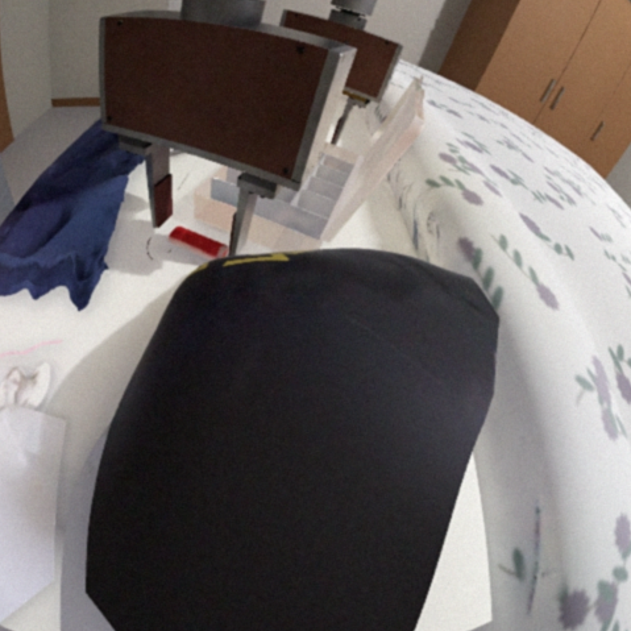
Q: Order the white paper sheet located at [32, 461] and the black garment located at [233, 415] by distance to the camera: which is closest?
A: black garment
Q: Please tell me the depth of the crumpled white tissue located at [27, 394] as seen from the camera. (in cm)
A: 15.4
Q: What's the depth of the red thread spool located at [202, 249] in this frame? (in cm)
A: 25.9
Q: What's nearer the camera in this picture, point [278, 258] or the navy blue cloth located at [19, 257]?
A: point [278, 258]
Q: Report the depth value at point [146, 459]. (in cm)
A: 10.7
